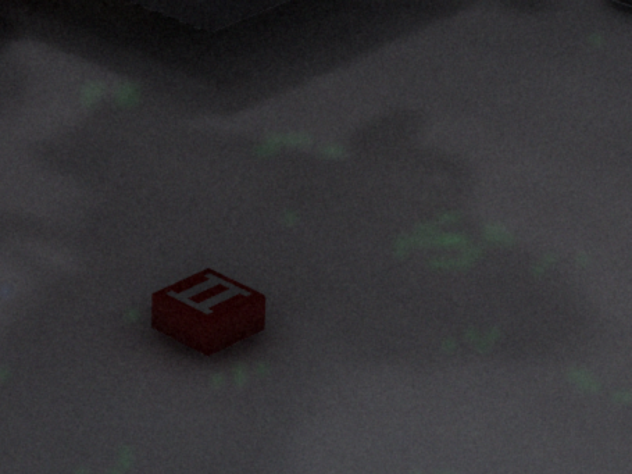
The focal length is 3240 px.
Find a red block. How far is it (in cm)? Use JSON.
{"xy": [178, 313], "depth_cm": 61.6}
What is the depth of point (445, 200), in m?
0.68
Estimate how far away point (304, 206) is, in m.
0.67
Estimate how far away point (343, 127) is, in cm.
70.7
